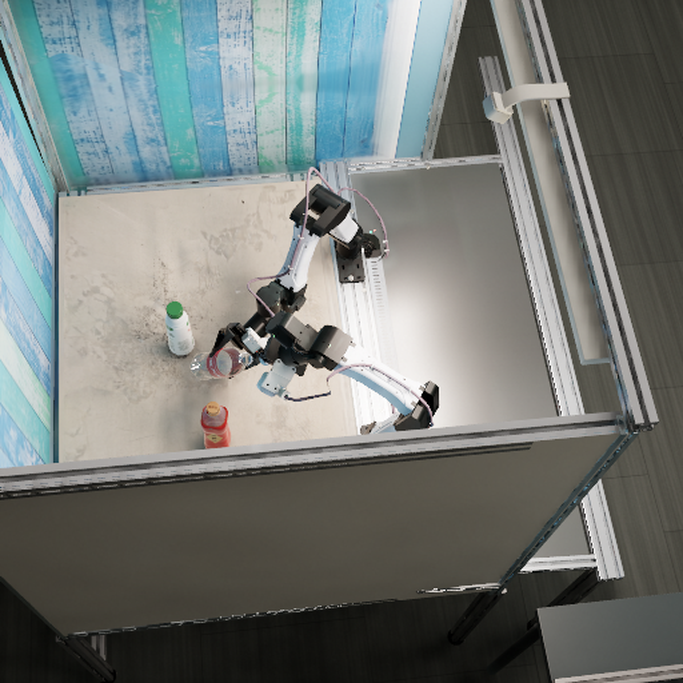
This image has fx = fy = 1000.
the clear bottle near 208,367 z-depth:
236 cm
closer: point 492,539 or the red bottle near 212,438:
Point 492,539
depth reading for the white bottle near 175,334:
244 cm
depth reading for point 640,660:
230 cm
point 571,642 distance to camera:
231 cm
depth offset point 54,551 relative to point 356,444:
22 cm
